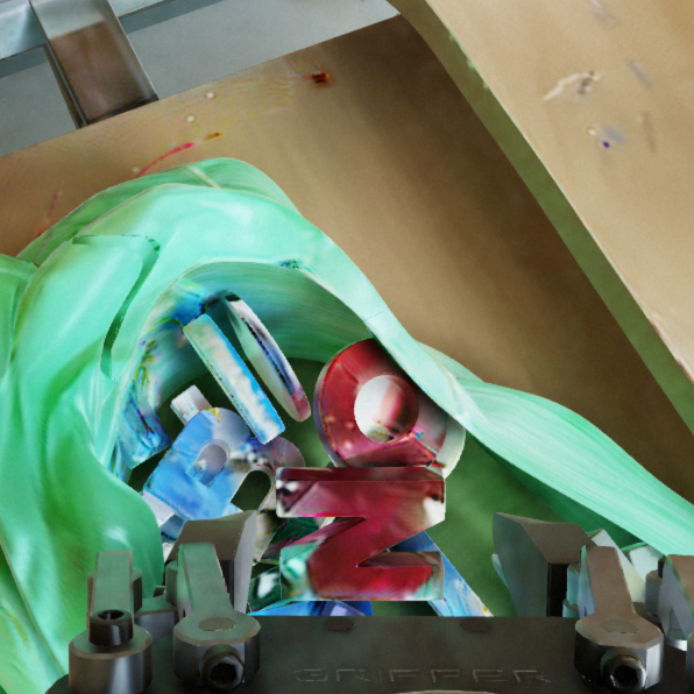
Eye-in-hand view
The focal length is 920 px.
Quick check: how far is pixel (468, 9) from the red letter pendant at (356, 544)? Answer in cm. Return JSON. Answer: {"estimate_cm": 18.1}
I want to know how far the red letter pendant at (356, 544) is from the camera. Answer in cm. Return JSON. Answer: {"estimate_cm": 26.9}
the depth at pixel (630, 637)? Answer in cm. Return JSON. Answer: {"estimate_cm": 11.7}
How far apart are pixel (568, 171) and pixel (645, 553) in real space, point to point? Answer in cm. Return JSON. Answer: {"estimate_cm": 11.8}
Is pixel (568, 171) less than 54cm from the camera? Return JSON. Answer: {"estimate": true}
